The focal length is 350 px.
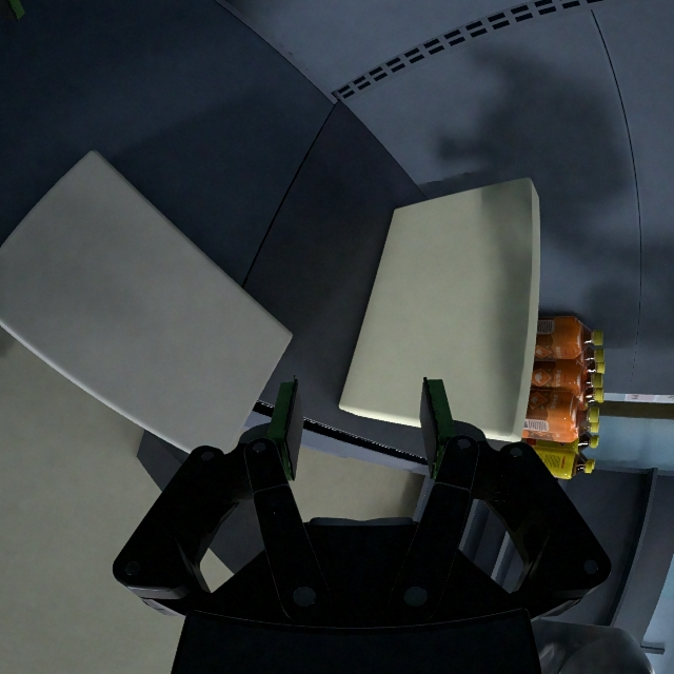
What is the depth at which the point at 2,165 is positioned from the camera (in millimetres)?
137

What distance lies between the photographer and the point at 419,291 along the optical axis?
341 millimetres

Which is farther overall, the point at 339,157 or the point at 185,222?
the point at 339,157

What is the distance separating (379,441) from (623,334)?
65.0 cm

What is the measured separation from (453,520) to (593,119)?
418 mm

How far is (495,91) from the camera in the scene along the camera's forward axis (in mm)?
283

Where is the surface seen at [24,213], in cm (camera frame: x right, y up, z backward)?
(-20.6, 8.2, -15.5)

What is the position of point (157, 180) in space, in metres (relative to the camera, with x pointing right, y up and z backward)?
(-0.137, 0.119, -0.223)

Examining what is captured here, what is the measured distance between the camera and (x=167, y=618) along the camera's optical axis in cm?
106.9

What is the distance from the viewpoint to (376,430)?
40.0 centimetres

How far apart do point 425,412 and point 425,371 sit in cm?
16.3

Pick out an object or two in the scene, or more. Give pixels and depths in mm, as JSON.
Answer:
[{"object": "orange tea bottle", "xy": [569, 411], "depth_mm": 576}]

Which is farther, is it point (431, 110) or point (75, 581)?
point (75, 581)

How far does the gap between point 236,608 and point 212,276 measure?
0.196 metres

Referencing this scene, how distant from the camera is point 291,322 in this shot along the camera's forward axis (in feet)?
1.034

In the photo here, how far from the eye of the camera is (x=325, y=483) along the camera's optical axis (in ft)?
5.737

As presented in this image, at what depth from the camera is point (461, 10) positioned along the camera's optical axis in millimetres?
204

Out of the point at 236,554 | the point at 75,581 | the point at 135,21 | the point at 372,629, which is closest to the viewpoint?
the point at 372,629
